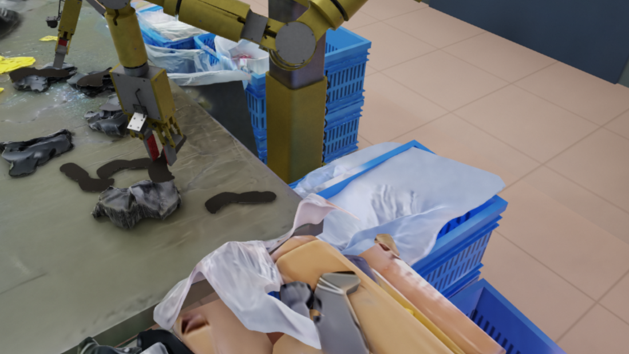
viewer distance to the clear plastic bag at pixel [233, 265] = 81 cm
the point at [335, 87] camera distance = 222 cm
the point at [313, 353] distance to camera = 77 cm
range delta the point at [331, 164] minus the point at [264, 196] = 38 cm
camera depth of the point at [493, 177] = 140 cm
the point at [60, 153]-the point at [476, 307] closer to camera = the point at [60, 153]
